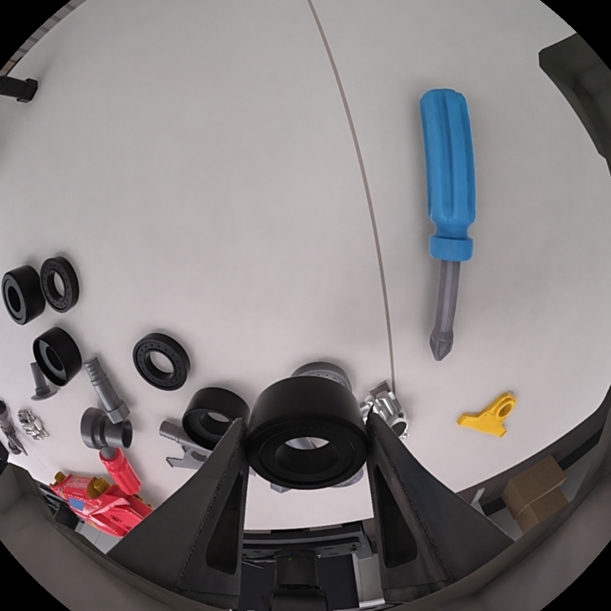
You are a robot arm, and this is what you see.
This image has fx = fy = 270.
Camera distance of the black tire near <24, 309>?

approximately 118 mm

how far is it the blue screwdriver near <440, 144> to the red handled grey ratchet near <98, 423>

approximately 297 mm

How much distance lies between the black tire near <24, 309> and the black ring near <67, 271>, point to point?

approximately 58 mm

